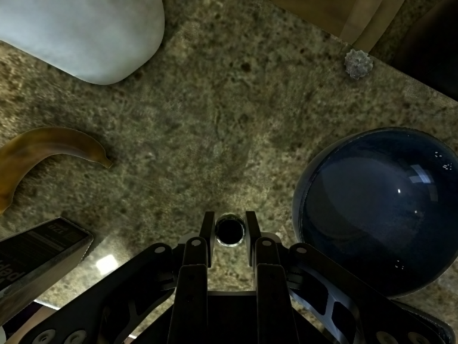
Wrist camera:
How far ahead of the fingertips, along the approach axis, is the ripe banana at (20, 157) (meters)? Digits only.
0.072

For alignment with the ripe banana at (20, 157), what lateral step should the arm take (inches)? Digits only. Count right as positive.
-9.2

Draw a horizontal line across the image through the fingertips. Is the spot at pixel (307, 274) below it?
yes

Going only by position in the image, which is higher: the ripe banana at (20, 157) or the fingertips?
the ripe banana at (20, 157)

